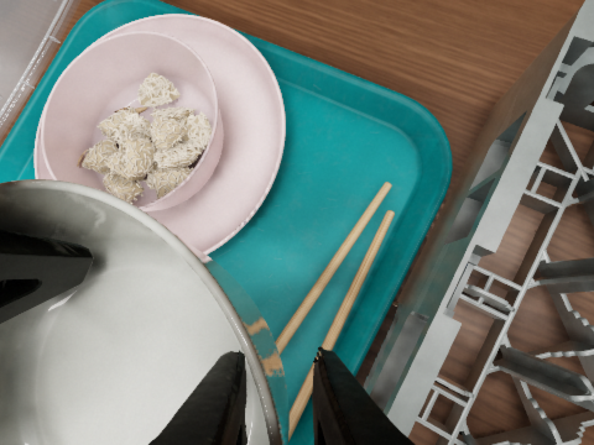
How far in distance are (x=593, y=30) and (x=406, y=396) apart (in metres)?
0.166

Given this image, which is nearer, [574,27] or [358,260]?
[574,27]

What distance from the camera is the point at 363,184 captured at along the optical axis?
279 mm

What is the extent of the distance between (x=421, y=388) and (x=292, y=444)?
0.126 meters

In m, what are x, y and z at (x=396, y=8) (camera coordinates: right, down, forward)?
(0.071, -0.154, 0.304)

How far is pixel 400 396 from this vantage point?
0.534 ft

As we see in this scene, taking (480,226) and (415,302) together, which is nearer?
(480,226)

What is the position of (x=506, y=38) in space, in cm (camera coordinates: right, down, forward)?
(14.0, -12.4, 28.9)

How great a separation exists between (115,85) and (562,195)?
300 mm

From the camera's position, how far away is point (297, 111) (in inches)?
11.58

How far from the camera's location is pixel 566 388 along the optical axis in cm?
17.3

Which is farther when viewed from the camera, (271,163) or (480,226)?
(271,163)

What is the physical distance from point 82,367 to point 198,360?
0.139 feet

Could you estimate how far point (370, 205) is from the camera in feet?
0.885

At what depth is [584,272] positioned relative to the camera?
0.207m

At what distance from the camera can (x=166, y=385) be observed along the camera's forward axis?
0.126 meters

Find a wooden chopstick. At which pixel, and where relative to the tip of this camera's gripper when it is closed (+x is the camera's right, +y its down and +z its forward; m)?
(369, 260), offset (0.048, -0.013, 0.167)

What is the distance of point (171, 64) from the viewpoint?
0.924 feet
